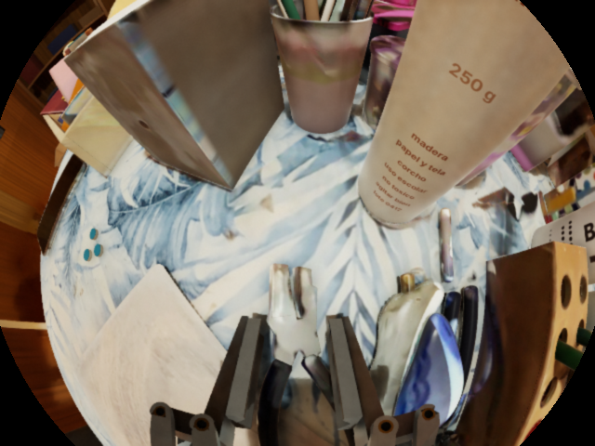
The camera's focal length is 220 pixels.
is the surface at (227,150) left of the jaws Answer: yes
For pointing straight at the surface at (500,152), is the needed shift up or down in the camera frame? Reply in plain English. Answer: As shown by the wrist cam, the gripper reaches the surface at (500,152) in aim by moving up.
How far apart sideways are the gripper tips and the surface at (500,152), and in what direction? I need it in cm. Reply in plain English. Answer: The left/right gap between the gripper fingers and the surface at (500,152) measures 14.6 cm right.
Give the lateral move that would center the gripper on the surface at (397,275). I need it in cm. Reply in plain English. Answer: I need to move sideways to line up with the surface at (397,275), and the move is 7.5 cm right.
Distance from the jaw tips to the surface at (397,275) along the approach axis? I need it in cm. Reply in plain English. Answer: The gripper's remaining advance to be level with the surface at (397,275) is 3.2 cm.
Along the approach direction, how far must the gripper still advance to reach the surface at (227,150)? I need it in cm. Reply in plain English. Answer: The surface at (227,150) lies ahead of the gripper tips, along the gripper axis, by 5.8 cm.
